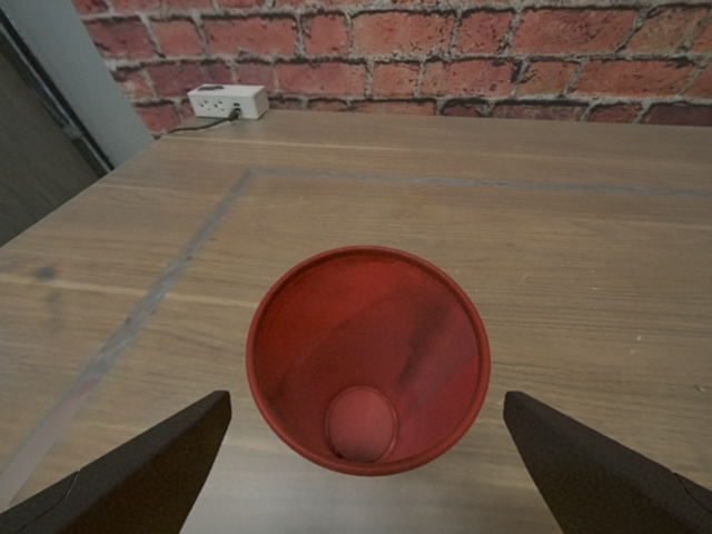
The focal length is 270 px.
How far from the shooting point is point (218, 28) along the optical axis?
0.515 meters

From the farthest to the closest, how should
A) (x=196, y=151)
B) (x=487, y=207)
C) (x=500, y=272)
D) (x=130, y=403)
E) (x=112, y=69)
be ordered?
1. (x=112, y=69)
2. (x=196, y=151)
3. (x=487, y=207)
4. (x=500, y=272)
5. (x=130, y=403)

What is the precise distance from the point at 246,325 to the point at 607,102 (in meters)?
0.769

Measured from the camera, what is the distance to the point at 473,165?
1.413 feet

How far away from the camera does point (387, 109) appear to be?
0.586 metres

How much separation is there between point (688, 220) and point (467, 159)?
0.930 feet

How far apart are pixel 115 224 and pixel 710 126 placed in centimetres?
107.2

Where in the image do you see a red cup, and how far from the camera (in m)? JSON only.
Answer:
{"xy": [315, 365], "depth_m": 0.148}

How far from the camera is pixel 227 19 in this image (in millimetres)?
502

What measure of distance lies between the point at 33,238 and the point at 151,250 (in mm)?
152

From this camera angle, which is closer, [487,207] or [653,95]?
[487,207]

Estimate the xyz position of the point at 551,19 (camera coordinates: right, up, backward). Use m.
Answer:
(0.331, 0.420, -0.450)

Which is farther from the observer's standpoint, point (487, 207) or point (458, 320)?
point (487, 207)

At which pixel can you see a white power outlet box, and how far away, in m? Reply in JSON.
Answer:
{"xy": [230, 110], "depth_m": 0.548}

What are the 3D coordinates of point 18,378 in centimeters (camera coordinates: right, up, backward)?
(-26.3, -8.7, -20.7)

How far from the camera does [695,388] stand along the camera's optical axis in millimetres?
201

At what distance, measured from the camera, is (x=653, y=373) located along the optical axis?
209 millimetres

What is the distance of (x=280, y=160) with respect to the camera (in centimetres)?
44.2

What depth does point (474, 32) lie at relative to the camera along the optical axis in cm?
48.0
